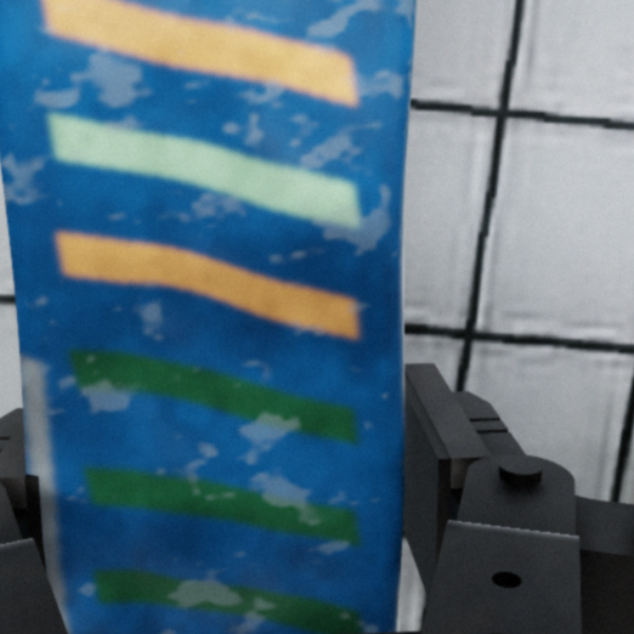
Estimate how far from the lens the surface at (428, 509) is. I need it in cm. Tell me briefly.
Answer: Roughly 13.0cm.
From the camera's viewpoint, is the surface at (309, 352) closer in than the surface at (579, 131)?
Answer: yes
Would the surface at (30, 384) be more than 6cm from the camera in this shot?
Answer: yes
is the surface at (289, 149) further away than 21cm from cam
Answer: no
